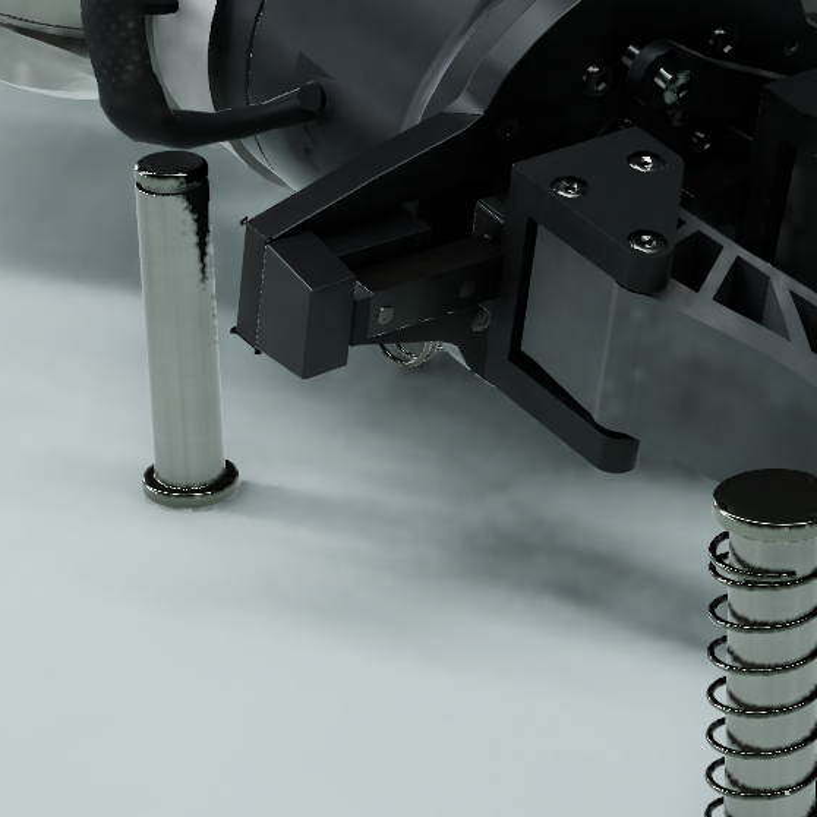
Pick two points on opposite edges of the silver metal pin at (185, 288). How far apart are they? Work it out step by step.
True size ≈ 6.0 cm
Endpoints: (182, 151), (191, 509)
Size in pixels = √((191 − 182)² + (509 − 151)²) = 358 px
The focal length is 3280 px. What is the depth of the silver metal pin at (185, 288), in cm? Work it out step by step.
Depth = focal length × true size ÷ size in pixels = 3280 × 6.0 ÷ 358 = 55.0 cm
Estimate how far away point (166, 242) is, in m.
0.524
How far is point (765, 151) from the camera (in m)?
0.517
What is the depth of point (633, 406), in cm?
48.4
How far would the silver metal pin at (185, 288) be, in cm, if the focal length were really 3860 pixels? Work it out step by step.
Depth = focal length × true size ÷ size in pixels = 3860 × 6.0 ÷ 358 = 64.7 cm
